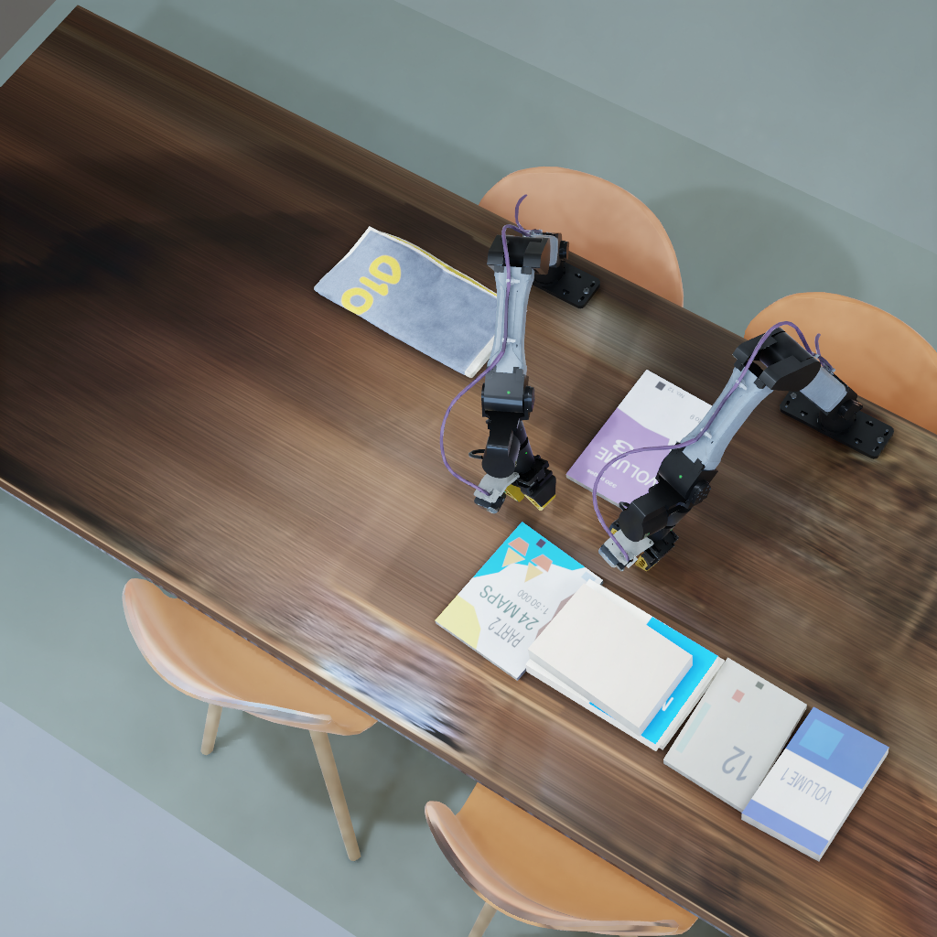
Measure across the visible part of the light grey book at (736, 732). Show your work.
Physical span: about 21.8 cm
Edges: (702, 787), (769, 681)
Span in the image = sqrt((769 - 702)^2 + (787 - 681)^2) = 125 px
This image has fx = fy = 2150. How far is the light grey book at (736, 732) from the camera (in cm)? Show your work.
Depth = focal length * physical span / span in the image = 2150 * 21.8 / 125 = 375.0 cm
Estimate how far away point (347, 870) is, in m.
4.31
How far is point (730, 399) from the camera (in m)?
3.47
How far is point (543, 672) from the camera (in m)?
3.62
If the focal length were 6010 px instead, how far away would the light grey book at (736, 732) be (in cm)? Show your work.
Depth = focal length * physical span / span in the image = 6010 * 21.8 / 125 = 1048.1 cm
